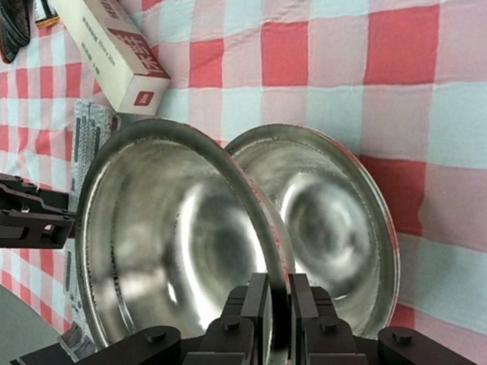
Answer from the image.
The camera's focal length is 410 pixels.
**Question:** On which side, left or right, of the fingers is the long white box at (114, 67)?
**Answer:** Left.

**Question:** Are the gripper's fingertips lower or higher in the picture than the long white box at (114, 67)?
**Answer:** Lower.

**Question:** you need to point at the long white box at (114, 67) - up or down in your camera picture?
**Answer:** Up.

